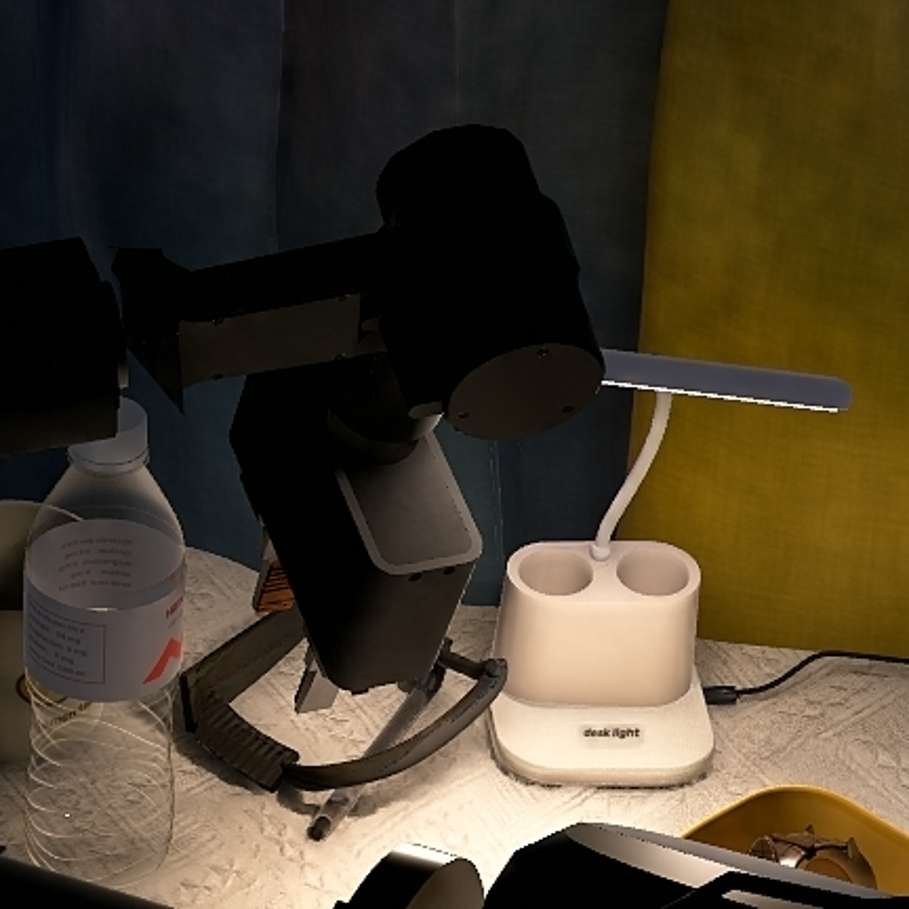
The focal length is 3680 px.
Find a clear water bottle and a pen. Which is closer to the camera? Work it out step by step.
Clear water bottle: at (99, 653), depth ≈ 149.3 cm
Pen: at (409, 705), depth ≈ 168.4 cm
Comparison: 149.3 < 168.4
Answer: clear water bottle
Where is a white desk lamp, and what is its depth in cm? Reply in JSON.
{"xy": [625, 710], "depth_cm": 169.3}
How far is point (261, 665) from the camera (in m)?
1.705
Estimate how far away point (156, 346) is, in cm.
126.4
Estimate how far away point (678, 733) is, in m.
1.680
